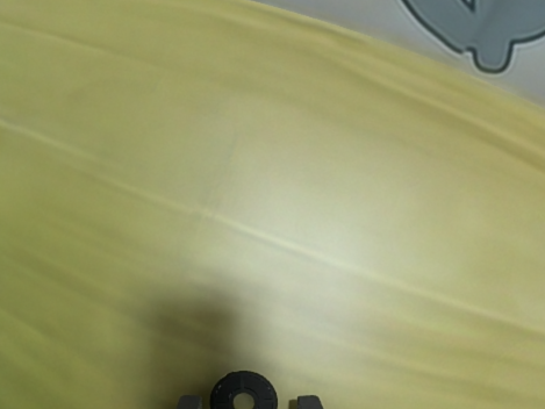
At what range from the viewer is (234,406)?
5.96 inches

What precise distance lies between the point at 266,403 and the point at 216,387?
2.1 cm

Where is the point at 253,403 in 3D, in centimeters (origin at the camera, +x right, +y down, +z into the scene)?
(-0.6, 8.1, 15.3)

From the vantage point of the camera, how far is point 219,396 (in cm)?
15.3

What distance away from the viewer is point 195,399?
0.14 meters

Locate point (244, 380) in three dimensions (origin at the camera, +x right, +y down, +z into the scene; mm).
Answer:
(-10, 71, 156)

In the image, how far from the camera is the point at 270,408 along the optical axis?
0.15 meters

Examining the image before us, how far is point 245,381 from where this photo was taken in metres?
0.15

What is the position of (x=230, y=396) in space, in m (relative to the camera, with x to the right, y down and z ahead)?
(-0.015, 0.077, 0.151)

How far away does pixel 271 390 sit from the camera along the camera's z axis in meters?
0.15

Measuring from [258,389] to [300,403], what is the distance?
23 millimetres

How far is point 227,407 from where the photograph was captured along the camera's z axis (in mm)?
151

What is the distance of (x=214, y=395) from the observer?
15.1 centimetres

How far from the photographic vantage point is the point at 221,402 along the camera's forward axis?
0.15m
